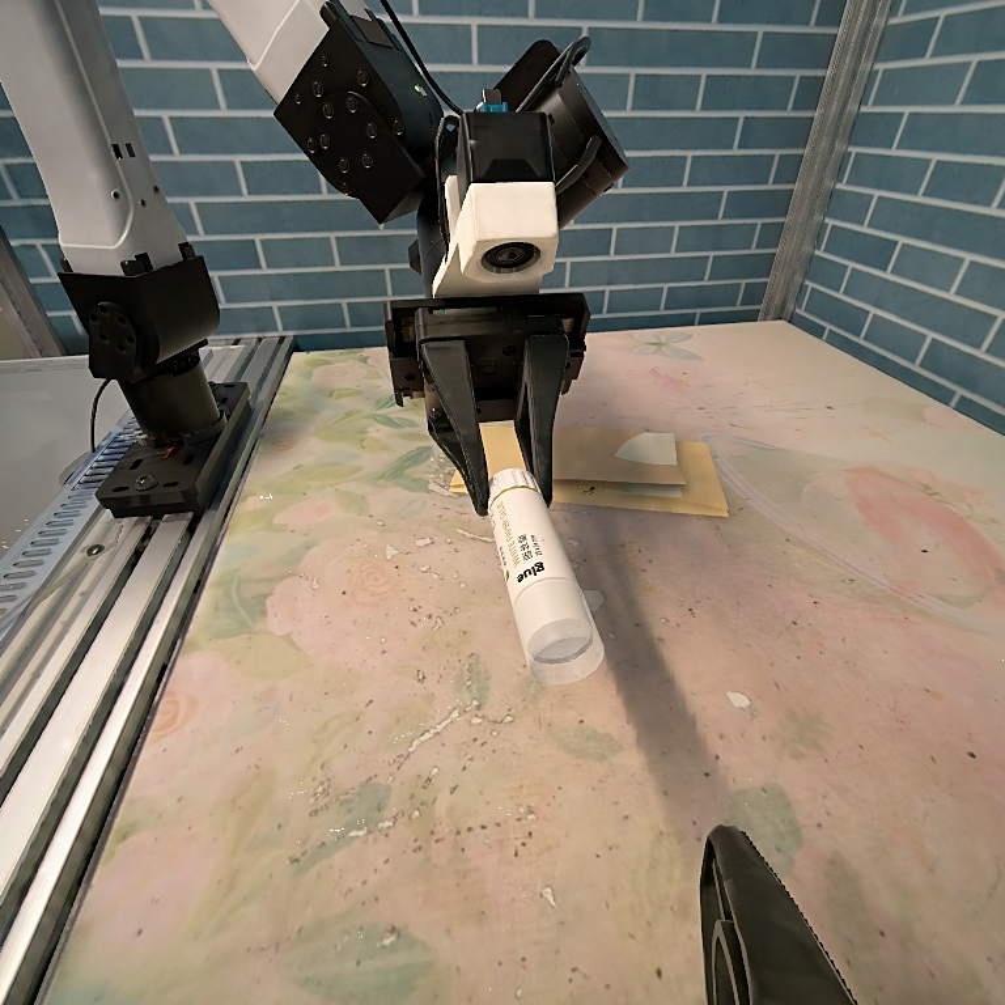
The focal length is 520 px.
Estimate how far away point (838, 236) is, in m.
0.705
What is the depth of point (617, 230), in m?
0.717
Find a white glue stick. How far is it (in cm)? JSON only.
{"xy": [516, 514], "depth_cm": 20.8}
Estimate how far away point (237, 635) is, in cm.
31.3
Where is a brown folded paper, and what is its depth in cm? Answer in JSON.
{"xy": [644, 458], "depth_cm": 45.4}
